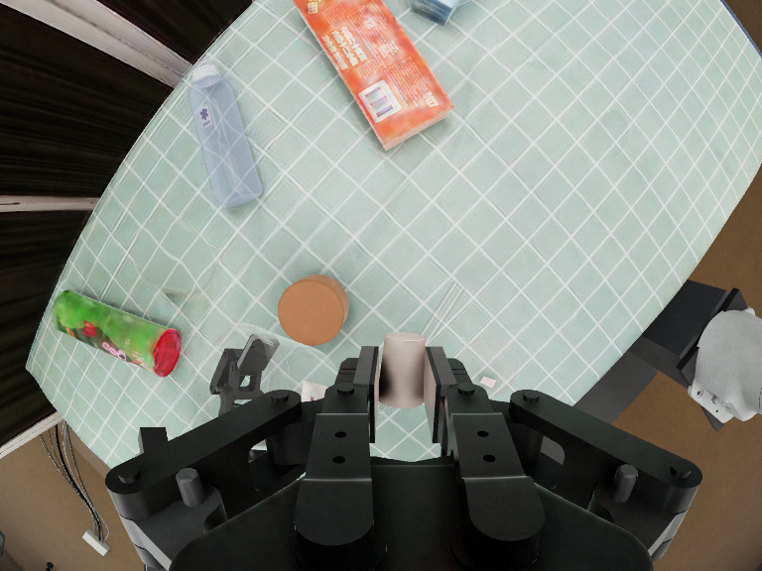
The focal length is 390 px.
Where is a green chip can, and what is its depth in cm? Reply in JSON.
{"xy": [92, 330], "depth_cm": 42.3}
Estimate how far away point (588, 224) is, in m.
0.443
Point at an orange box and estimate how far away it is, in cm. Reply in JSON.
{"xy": [396, 101], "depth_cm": 37.2}
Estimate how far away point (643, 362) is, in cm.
103.7
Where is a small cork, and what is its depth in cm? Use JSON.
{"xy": [395, 376], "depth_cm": 14.4}
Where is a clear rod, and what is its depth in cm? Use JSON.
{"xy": [446, 307], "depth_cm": 44.7}
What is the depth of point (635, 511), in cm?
6.0
